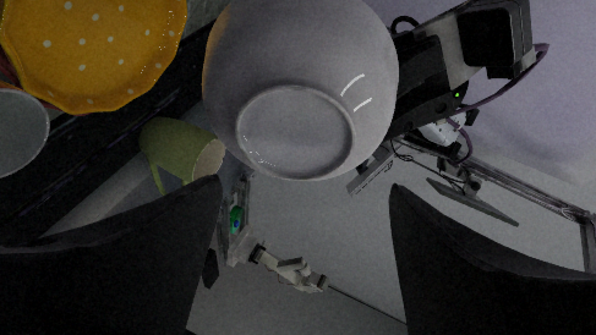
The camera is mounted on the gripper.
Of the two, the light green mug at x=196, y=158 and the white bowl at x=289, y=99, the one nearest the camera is the white bowl.
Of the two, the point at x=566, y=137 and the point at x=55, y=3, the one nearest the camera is the point at x=55, y=3.
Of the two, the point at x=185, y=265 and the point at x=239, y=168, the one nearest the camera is the point at x=185, y=265.
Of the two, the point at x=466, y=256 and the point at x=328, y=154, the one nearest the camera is the point at x=466, y=256.
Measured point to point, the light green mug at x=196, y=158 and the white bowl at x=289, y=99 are 14.1 inches apart.
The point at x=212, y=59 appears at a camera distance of 6.3 inches.
